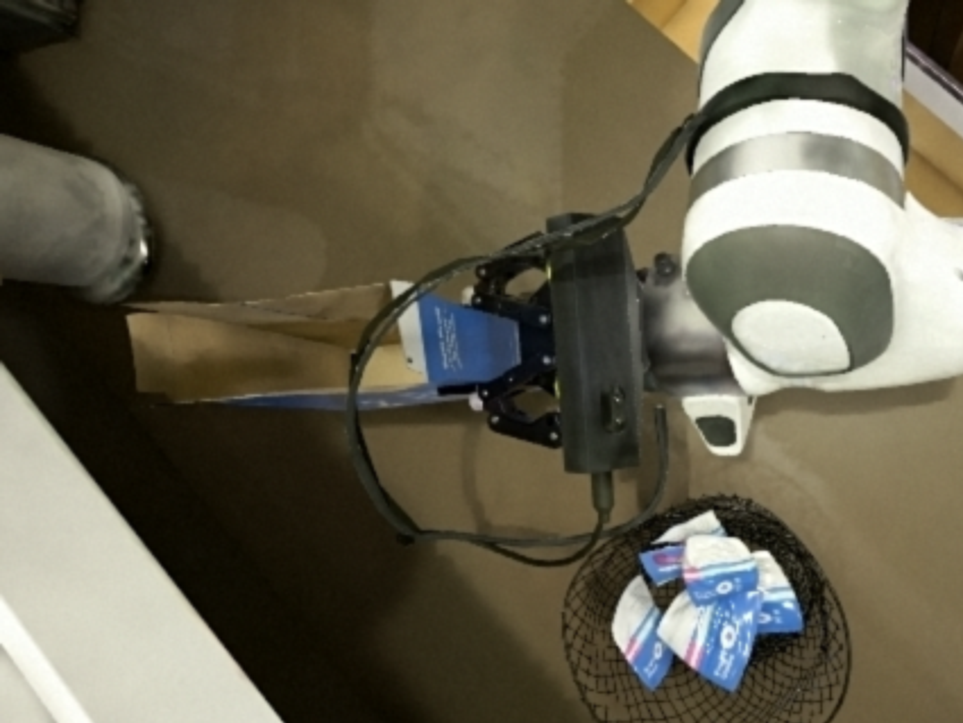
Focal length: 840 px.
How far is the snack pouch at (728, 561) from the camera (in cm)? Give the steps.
Physical size: about 5.3 cm
Edges: (684, 575), (752, 554)
Size in the image = sqrt((752 - 684)^2 + (575 - 554)^2) = 71 px
Depth = focal length * physical size / size in the image = 840 * 5.3 / 71 = 62.7 cm
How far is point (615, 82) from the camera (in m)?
0.699
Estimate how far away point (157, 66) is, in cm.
83.2
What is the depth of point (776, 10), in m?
0.367
